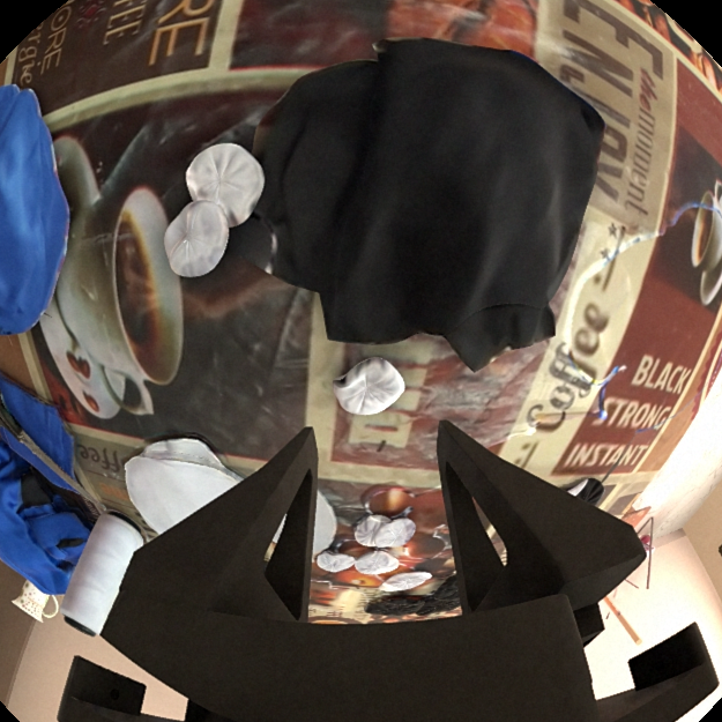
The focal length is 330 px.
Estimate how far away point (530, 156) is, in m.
0.075
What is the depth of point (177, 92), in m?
0.077
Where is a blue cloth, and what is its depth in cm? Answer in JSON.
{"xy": [29, 231], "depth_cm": 9.3}
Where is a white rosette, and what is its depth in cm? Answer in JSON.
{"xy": [382, 380], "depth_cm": 13.6}
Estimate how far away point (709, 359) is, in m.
0.138
